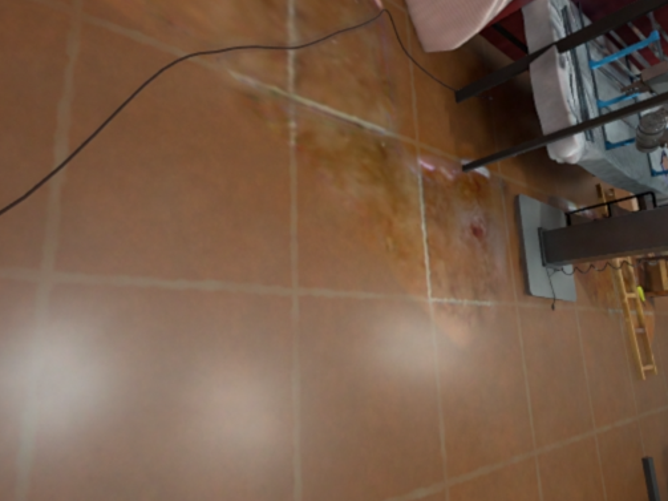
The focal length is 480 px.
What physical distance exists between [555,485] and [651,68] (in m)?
1.69

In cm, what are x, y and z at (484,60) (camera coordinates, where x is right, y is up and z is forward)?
(75.4, 95.8, 235.1)

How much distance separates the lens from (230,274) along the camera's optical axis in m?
1.21

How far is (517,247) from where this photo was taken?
222.4cm

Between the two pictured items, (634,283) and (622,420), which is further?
(634,283)

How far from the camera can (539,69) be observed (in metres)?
1.79

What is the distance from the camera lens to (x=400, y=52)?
1.88 meters

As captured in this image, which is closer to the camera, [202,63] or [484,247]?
[202,63]

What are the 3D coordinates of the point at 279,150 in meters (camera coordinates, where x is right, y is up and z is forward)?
(-0.160, 0.294, 1.381)

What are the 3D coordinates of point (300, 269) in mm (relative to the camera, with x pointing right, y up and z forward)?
(-95, -51, 1361)

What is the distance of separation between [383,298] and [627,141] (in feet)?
3.92

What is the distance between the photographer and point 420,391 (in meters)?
1.61

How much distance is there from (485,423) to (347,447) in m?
0.70

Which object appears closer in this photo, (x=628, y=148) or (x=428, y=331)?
(x=428, y=331)

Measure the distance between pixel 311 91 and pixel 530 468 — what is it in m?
1.69

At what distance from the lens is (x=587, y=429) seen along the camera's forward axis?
2.36 m

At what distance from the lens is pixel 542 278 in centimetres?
225.8

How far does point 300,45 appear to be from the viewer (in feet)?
4.93

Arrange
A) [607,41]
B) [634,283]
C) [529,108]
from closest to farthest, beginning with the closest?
[607,41]
[529,108]
[634,283]

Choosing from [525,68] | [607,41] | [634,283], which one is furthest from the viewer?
[634,283]

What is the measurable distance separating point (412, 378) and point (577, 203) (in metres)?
1.82

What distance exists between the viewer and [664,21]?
7.249 feet

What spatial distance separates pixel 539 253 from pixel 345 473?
1467 millimetres
